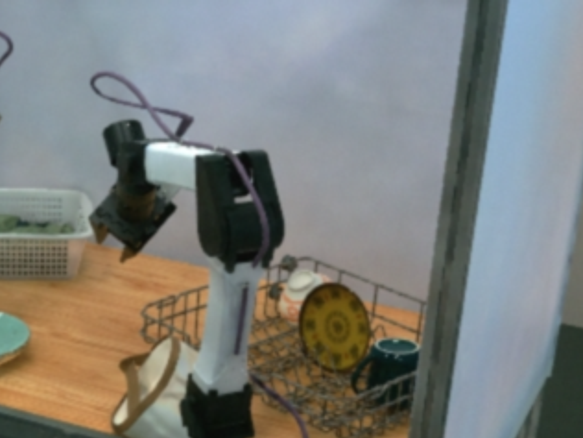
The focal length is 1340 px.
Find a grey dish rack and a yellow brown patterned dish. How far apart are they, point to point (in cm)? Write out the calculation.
Grey dish rack: at (275, 289), depth ≈ 243.9 cm
Yellow brown patterned dish: at (336, 311), depth ≈ 221.1 cm
Gap in the image plane ≈ 10.6 cm
Depth gap = 243.9 - 221.1 = 22.8 cm
Total distance = sqrt(gap in the image plane^2 + depth gap^2) = sqrt(10.6^2 + 22.8^2) = 25.1 cm
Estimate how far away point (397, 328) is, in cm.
241.7
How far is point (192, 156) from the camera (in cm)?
170.7
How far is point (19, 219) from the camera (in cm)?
263.2
